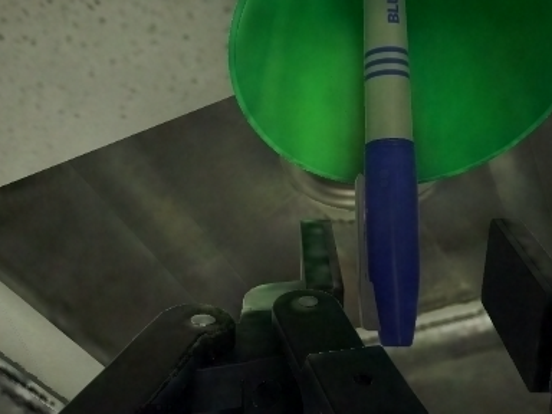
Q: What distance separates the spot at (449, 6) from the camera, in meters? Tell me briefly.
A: Along the camera's viewing axis, the spot at (449, 6) is 0.21m out.
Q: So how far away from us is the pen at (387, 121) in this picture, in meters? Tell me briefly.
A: From the viewpoint of this photo, the pen at (387, 121) is 0.17m away.
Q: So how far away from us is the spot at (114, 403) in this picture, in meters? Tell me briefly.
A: From the viewpoint of this photo, the spot at (114, 403) is 0.10m away.
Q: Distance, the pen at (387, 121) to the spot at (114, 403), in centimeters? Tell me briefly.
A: A straight line from the pen at (387, 121) to the spot at (114, 403) would be 10cm long.
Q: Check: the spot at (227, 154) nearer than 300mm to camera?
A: No.
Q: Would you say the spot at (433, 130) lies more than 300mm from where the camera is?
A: No.
